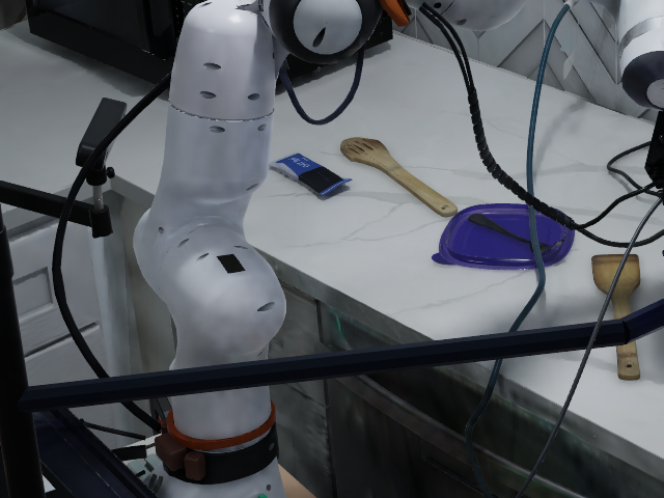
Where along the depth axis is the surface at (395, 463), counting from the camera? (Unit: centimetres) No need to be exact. 246 cm
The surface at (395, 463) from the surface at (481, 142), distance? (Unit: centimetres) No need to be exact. 61 cm
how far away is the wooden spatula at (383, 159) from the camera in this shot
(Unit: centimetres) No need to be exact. 272 cm
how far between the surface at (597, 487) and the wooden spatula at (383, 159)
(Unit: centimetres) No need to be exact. 73 cm
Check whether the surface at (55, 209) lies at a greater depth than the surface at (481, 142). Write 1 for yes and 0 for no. 1
